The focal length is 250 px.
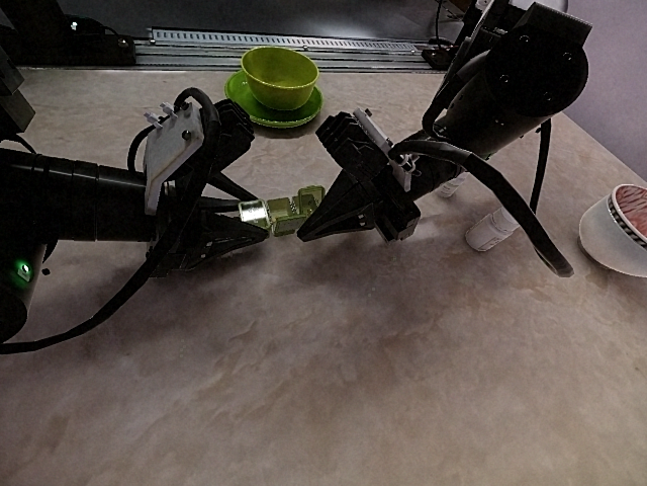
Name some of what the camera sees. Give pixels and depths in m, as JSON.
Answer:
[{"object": "lime green bowl", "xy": [265, 78], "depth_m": 0.407}, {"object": "white pill bottle", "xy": [485, 234], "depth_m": 0.301}, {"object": "white bowl", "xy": [596, 243], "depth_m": 0.321}]

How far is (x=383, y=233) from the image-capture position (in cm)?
24.8

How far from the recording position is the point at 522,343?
0.27 meters

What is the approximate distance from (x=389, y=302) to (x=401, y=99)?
0.42 meters

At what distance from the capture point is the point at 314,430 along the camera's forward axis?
199 millimetres

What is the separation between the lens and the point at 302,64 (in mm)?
397

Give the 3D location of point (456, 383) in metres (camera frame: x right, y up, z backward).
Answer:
(0.128, -0.134, -0.237)

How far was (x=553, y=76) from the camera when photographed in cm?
14.3

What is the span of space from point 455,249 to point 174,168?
0.32 metres

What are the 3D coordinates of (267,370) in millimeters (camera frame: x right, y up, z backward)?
(-49, -111, -215)

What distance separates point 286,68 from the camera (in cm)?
40.8

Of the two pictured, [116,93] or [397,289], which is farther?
[116,93]

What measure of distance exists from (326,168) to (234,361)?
10.37 inches

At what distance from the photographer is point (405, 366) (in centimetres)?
23.7

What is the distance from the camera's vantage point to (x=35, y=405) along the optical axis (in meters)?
0.18

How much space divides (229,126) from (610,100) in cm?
83.9

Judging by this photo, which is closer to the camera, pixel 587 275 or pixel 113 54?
pixel 587 275

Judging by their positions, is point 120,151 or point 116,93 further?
point 116,93
